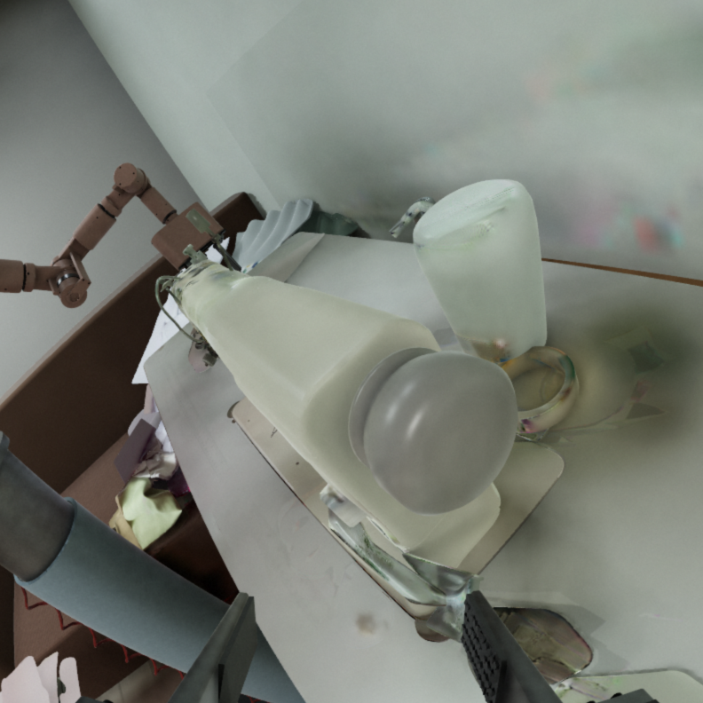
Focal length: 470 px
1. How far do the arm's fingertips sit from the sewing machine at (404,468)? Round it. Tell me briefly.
I'd put it at 3 inches.
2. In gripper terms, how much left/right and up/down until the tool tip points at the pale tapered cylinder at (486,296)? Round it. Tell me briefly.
5 inches right and 6 inches up.
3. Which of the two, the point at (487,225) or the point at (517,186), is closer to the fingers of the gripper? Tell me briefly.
That would be the point at (487,225).
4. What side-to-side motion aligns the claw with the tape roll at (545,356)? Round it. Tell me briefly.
Close to 7 inches right.
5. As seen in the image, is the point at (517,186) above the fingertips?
Yes.
